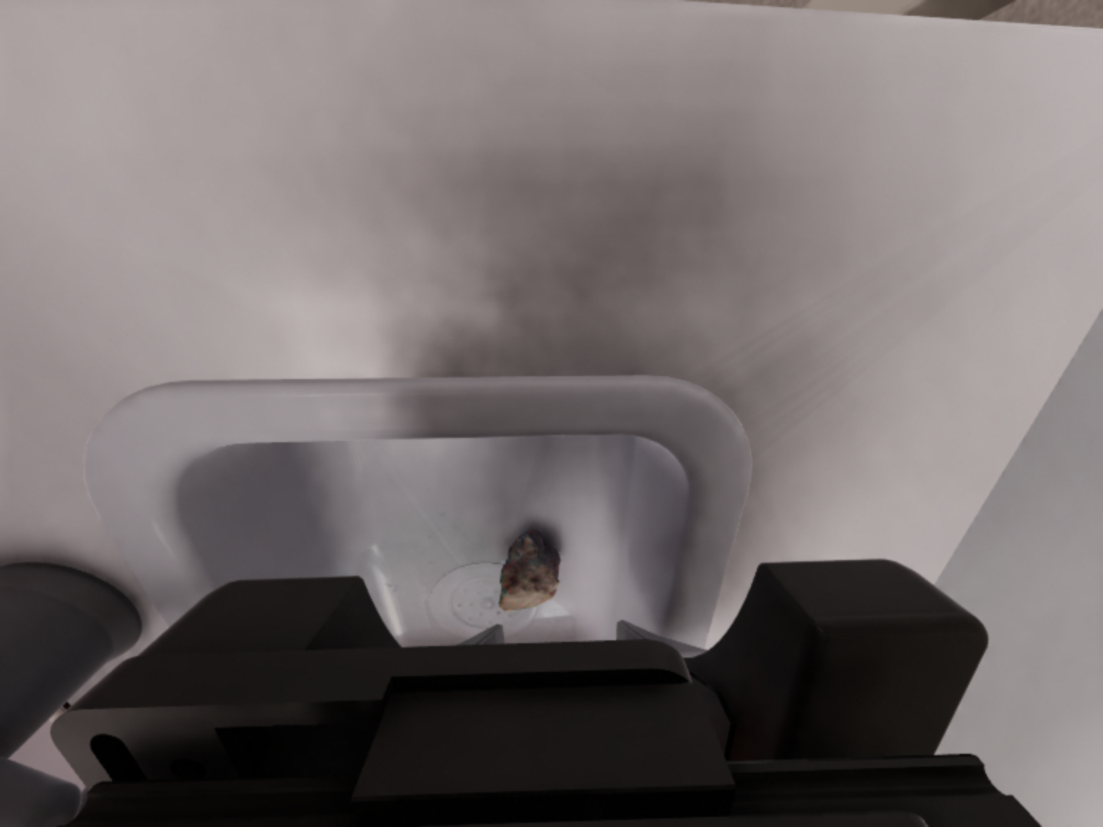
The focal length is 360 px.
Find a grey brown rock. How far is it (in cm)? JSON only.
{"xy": [530, 566], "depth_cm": 16.9}
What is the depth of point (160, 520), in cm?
9.7
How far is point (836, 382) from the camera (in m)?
0.10
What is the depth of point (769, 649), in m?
0.05
